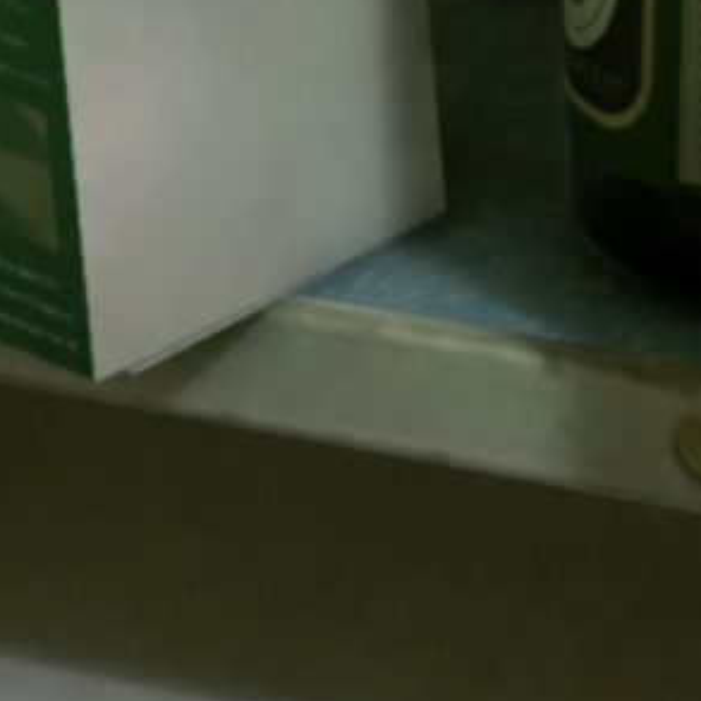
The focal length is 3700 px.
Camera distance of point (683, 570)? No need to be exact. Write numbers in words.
Seventy-one centimetres

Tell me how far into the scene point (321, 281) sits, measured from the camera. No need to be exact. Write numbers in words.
Fifty-nine centimetres

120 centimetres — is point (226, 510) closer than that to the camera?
Yes

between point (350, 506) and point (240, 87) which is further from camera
Point (350, 506)

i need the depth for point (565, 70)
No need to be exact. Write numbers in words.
Fifty-nine centimetres

